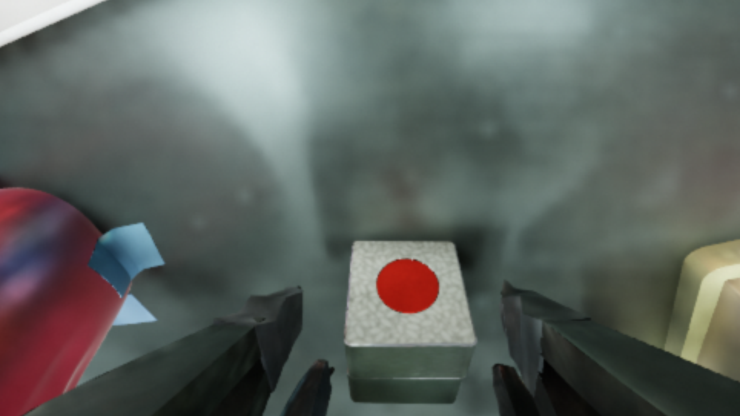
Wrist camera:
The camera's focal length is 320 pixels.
Q: check: width of the sushi slice at pixel column 409, row 318 < 19 millimetres?
A: No.
